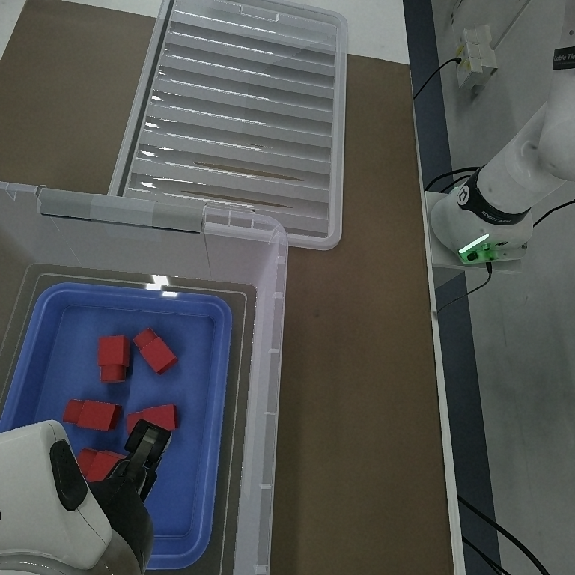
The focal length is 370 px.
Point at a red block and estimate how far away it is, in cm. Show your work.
Position in the image: (151, 352)
Endpoints: (140, 333), (168, 368)
Size in the image = sqrt((168 - 140)**2 + (368 - 333)**2) = 45 px
Actual size ~ 6.4 cm
Distance = focal length * actual size / size in the image = 370 * 6.4 / 45 = 52.6 cm
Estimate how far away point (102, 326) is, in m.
0.523
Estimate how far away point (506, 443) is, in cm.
122.3
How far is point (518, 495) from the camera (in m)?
1.152
